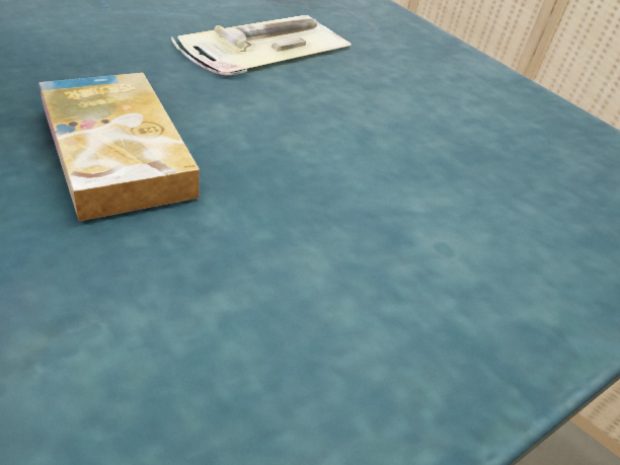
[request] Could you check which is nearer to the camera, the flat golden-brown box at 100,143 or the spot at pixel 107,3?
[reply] The flat golden-brown box at 100,143
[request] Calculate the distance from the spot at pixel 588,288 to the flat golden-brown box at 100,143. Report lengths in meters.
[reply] 0.372 metres
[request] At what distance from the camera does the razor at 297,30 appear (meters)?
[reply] 0.653 metres
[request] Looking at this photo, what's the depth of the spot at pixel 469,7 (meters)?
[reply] 1.336 metres
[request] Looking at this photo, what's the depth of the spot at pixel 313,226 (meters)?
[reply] 0.407 metres
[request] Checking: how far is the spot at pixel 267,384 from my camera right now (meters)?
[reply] 0.303 metres
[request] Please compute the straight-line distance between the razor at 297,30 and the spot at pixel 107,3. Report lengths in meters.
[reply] 0.231 metres
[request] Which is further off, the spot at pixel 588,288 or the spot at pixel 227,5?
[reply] The spot at pixel 227,5
